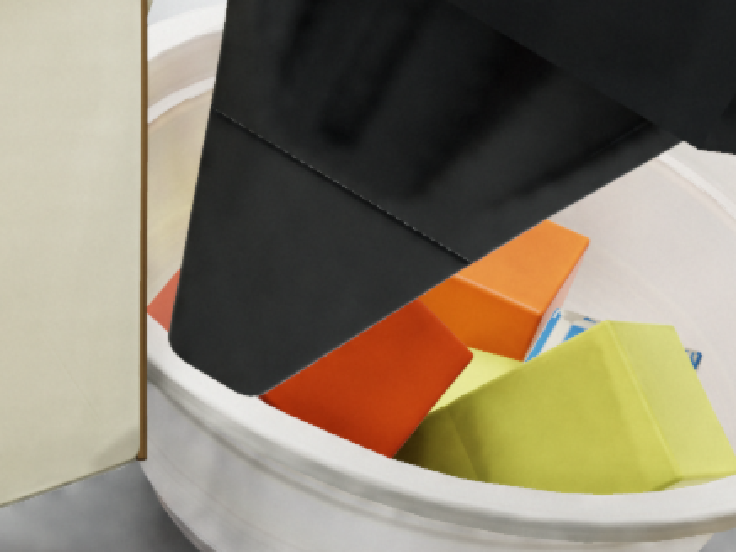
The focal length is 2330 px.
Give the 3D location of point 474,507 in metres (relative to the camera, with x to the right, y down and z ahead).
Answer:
(0.016, 0.035, 0.349)

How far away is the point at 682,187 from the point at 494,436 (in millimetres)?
94

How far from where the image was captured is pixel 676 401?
385mm

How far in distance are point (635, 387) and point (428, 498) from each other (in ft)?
0.150

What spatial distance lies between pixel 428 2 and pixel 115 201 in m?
0.162

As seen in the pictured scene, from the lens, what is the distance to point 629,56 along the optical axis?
15.4 centimetres

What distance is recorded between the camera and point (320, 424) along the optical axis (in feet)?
1.201

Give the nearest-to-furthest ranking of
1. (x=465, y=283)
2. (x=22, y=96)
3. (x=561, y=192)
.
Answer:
1. (x=561, y=192)
2. (x=22, y=96)
3. (x=465, y=283)

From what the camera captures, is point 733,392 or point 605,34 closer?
point 605,34

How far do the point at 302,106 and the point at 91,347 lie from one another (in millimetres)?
145

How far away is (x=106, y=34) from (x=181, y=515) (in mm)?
87

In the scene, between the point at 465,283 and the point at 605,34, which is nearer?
the point at 605,34

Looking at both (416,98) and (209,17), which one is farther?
(209,17)

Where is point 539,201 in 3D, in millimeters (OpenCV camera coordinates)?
(15, -7, 205)

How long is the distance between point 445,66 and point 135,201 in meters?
0.159

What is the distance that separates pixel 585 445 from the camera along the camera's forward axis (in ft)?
1.244

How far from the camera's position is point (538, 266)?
0.444 metres

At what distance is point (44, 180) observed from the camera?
362 mm

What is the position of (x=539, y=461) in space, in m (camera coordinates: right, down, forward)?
(0.028, 0.031, 0.383)

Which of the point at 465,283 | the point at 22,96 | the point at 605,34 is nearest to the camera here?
the point at 605,34

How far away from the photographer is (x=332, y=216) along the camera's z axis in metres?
0.217

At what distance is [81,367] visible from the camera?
0.349 meters

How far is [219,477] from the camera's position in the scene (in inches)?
15.06
